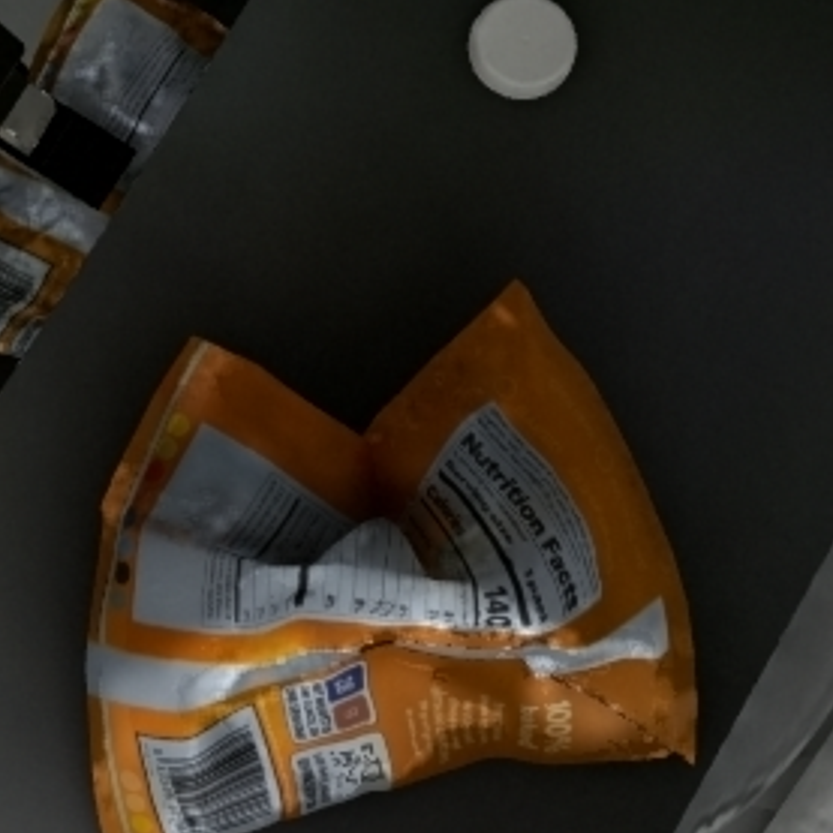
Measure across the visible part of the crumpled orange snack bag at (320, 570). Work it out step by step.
Real size: about 13.6 cm
Edge pixels: (90, 611), (655, 512)
Size in the image = sqrt((655 - 90)^2 + (611 - 512)^2) = 574 px
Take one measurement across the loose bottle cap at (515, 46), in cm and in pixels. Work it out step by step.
Real size: about 2.8 cm
Edge pixels: (469, 46), (576, 46)
Size in the image = 576 - 469 = 107 px
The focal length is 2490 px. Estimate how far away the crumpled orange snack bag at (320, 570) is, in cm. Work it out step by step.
Distance = focal length * real size / size in the image = 2490 * 13.6 / 574 = 59.0 cm
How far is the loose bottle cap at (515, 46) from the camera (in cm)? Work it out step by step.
Distance = focal length * real size / size in the image = 2490 * 2.8 / 107 = 65.2 cm
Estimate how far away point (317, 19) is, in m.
0.663
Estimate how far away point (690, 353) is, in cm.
64.1
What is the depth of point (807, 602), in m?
0.681
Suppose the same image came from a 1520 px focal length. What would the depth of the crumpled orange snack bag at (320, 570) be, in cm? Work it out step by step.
Distance = focal length * real size / size in the image = 1520 * 13.6 / 574 = 36.0 cm
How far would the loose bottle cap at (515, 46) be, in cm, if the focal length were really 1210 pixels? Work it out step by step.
Distance = focal length * real size / size in the image = 1210 * 2.8 / 107 = 31.7 cm
